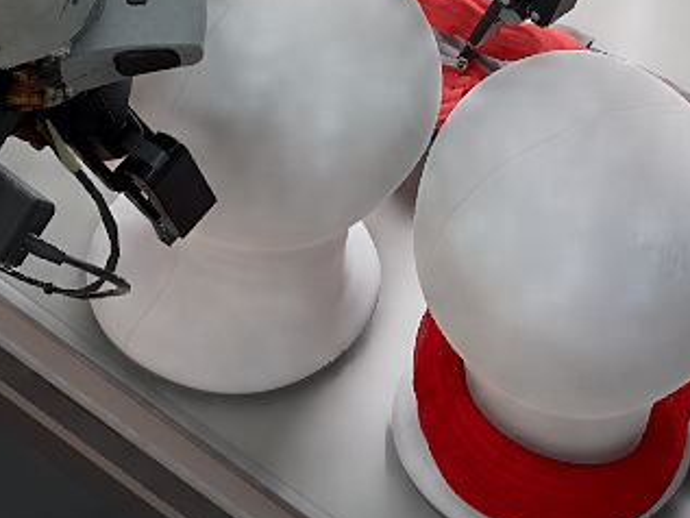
> Point (14, 253) — depth, in metres?
2.04m
> If I'm looking through this camera, how far away is point (423, 25), in metres?
2.24m
> From this vantage point, how far off is point (257, 447), in metres?
2.36m
> 5.2m — is point (571, 303) closer than that to the camera? Answer yes or no.
Yes
